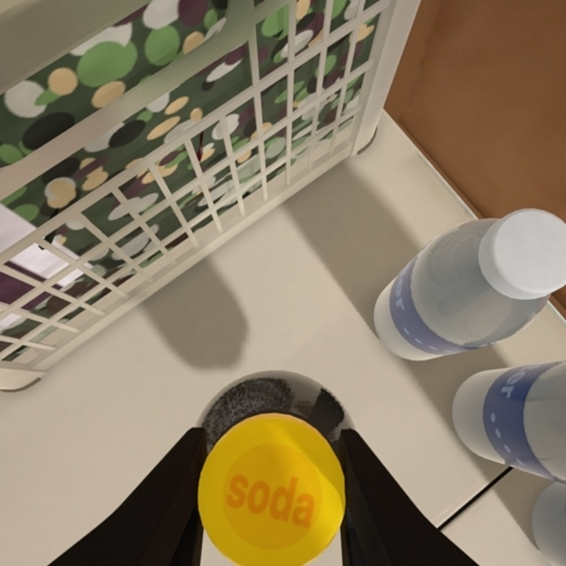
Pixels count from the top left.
The white snack crate at 79,330 closer than pixel 323,42?
A) No
B) Yes
A
what is distance between pixel 237,143 and the white snack crate at 79,330
A) 32.5 centimeters
B) 71.3 centimeters
C) 14.8 centimeters
D) 6.7 centimeters
C
Which is closest to the camera between pixel 74,300 and pixel 62,271?
A) pixel 62,271
B) pixel 74,300
A
Could you figure out which of pixel 237,143 and pixel 300,7 is farther away?
A) pixel 237,143
B) pixel 300,7
A
Which is further into the scene, pixel 479,321 or pixel 337,42?
A) pixel 337,42
B) pixel 479,321
A
Compute the norm of the vector from pixel 74,300 to pixel 323,42.
A) 65.3 centimeters
B) 33.7 centimeters
C) 17.3 centimeters
C
What is the Euclidean distance between pixel 62,271 and pixel 479,321?
A) 39.0 centimeters
B) 17.9 centimeters
C) 3.7 centimeters
D) 8.2 centimeters
B
Based on this photo, what's the distance between pixel 337,42 and pixel 300,7?
A) 2.9 centimeters
B) 4.5 centimeters
B
